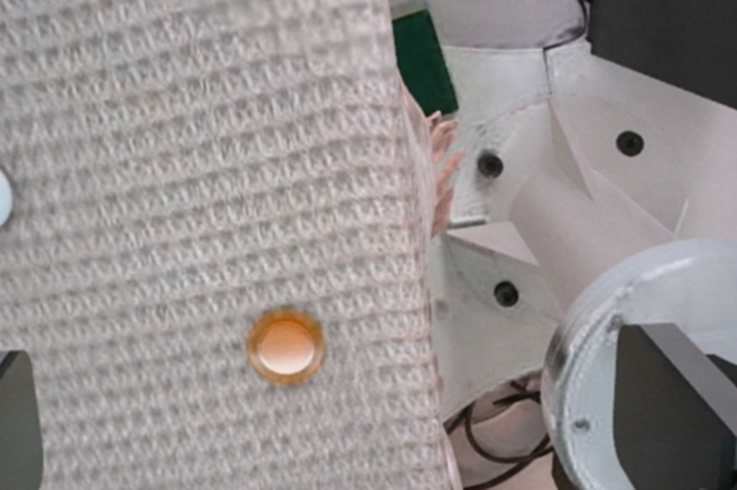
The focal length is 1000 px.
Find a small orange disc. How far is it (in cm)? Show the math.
Pixel: (278, 360)
Endpoints: (246, 346), (325, 346)
Size in the image = 325 - 246 = 79 px
Physical size ≈ 3.0 cm
Distance from the camera = focal length · physical size / size in the image = 1000 · 3.0 / 79 = 38.0 cm
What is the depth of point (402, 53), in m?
1.011
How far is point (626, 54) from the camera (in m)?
0.910
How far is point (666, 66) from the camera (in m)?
0.802
